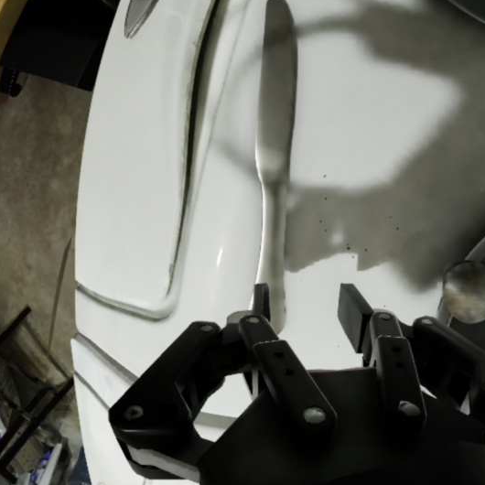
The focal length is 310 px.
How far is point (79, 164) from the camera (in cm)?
97.3
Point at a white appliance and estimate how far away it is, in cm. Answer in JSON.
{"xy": [116, 238], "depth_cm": 23.4}
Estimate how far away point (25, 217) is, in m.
1.035
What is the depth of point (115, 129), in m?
0.206
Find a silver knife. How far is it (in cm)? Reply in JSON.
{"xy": [277, 113], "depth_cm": 15.7}
